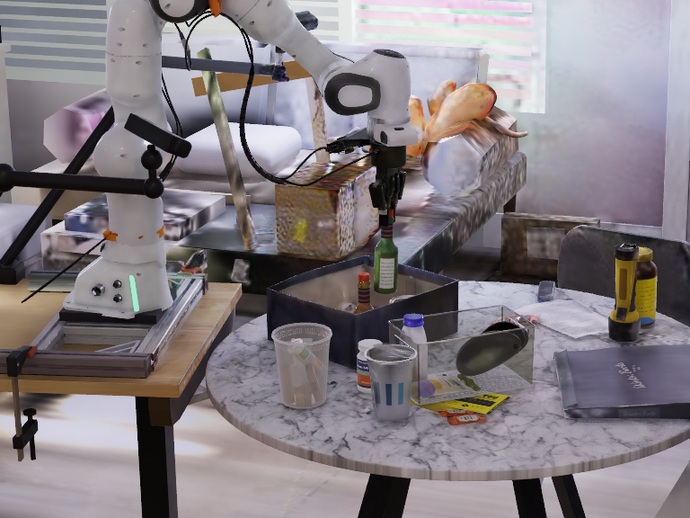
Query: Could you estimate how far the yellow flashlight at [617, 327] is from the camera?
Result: Roughly 357 cm.
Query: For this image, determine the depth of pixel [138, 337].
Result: 347 cm from the camera.
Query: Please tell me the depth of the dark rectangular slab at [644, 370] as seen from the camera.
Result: That's 335 cm.
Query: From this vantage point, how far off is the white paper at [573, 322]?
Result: Looks like 368 cm.
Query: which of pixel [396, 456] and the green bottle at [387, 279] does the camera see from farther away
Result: The green bottle at [387, 279], it's more distant.
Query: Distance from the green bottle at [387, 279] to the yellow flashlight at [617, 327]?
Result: Approximately 49 cm.
